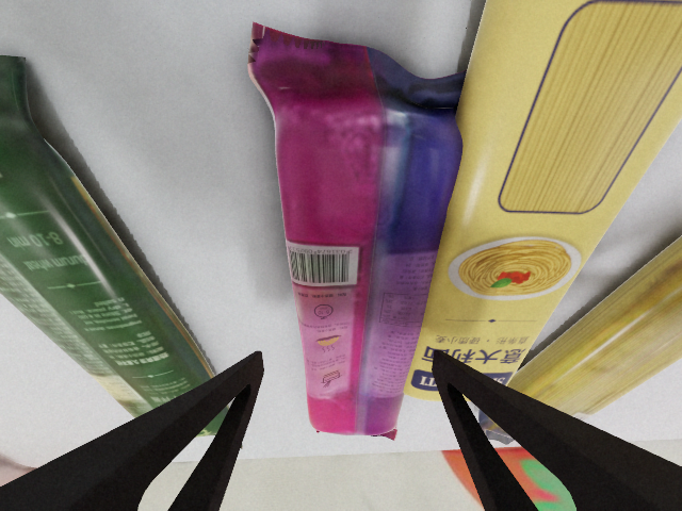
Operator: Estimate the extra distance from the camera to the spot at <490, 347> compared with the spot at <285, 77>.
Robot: Estimated 56 millimeters.
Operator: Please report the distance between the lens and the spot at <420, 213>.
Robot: That's 89 millimeters.
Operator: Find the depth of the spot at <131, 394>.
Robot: 162 millimeters or so.
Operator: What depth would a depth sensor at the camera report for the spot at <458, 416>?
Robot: Estimated at 82 millimeters.
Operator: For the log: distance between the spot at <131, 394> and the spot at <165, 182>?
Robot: Approximately 180 millimeters.
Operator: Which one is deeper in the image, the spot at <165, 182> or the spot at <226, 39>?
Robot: Farther: the spot at <165, 182>
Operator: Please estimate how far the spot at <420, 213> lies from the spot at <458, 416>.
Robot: Roughly 87 millimeters.
